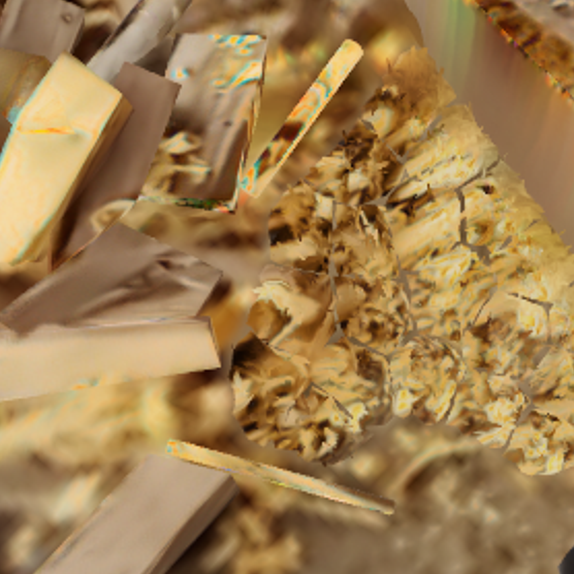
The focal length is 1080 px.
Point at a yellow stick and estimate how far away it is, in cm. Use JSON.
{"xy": [341, 69], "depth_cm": 74.7}
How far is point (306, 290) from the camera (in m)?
0.72
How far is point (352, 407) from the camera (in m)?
0.73
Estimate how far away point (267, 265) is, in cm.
72.5
